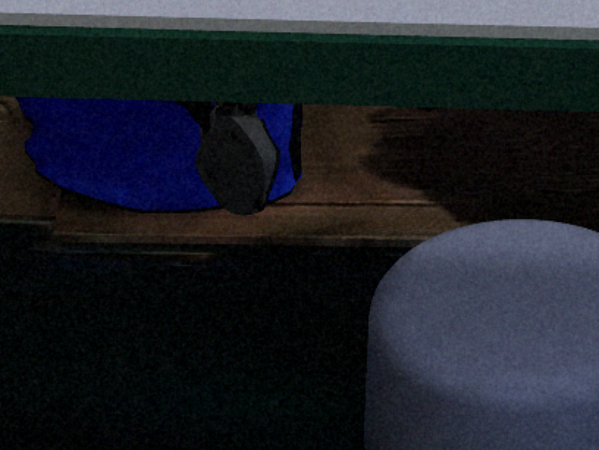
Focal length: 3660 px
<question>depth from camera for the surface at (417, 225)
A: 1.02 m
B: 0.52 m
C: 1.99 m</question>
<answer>C</answer>
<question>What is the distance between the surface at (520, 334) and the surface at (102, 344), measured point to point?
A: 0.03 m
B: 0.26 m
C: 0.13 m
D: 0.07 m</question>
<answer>B</answer>
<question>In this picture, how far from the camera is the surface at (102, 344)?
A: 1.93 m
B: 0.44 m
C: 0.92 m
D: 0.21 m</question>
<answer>A</answer>
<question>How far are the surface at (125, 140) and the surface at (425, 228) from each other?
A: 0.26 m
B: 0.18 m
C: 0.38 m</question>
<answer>B</answer>
